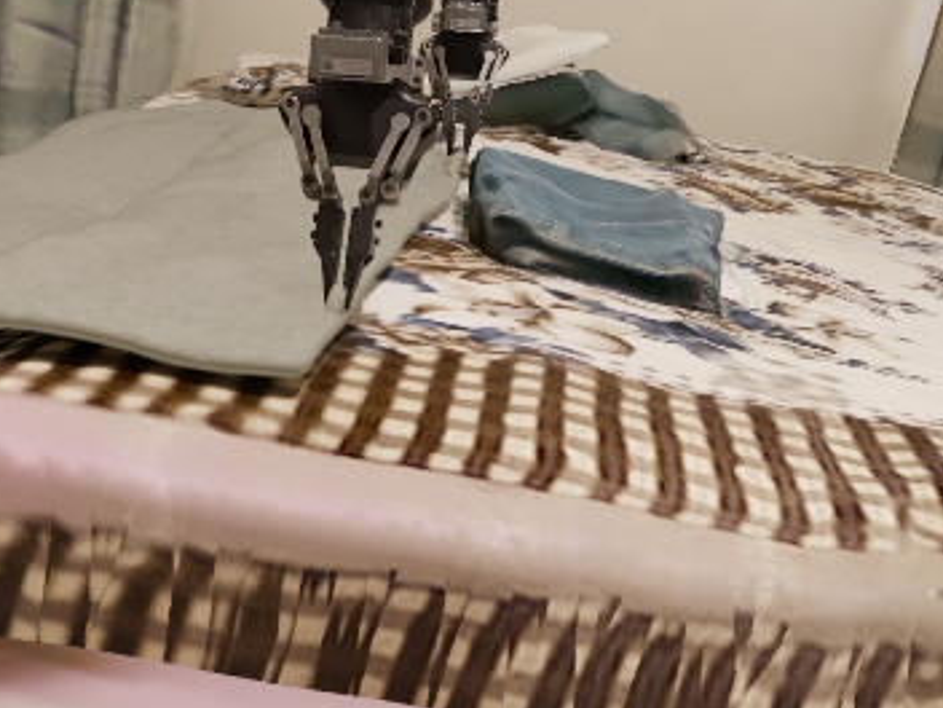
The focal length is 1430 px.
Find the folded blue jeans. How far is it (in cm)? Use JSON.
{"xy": [545, 199], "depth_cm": 122.7}
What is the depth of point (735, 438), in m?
0.79
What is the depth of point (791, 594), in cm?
66.7
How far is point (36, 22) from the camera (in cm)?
240.1
